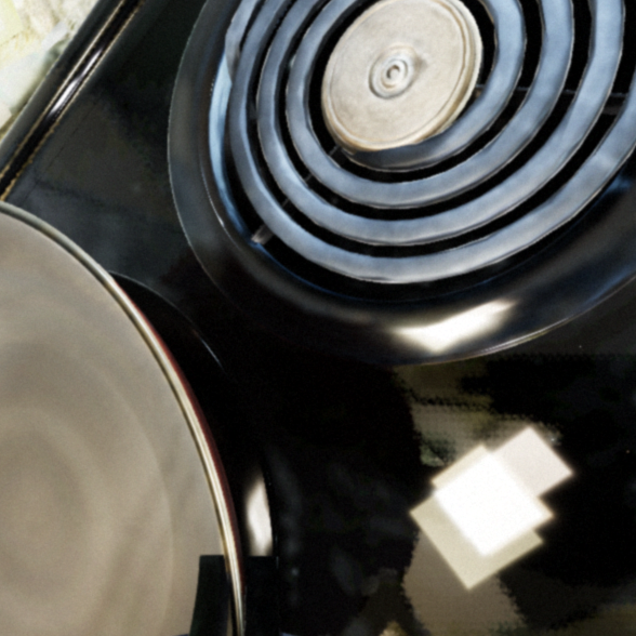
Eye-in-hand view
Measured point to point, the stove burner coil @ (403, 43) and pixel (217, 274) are 10 cm apart.
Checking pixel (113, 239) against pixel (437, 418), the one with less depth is pixel (437, 418).
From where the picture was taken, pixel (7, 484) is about 19 cm away.
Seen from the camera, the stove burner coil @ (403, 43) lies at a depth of 19 cm.
